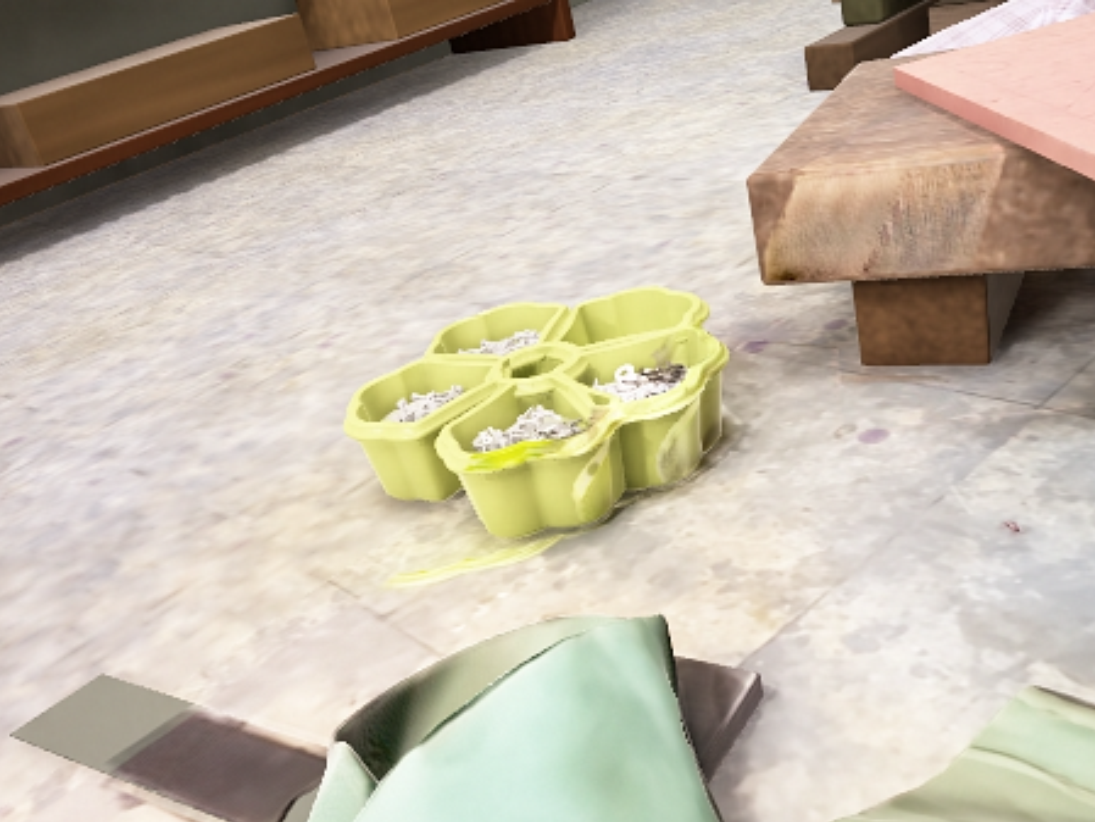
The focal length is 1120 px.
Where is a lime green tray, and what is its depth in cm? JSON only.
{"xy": [613, 452], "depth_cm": 58.8}
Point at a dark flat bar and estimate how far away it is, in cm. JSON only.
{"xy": [176, 759], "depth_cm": 49.6}
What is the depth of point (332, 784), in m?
0.40
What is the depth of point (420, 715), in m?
0.45
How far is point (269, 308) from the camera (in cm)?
109.0
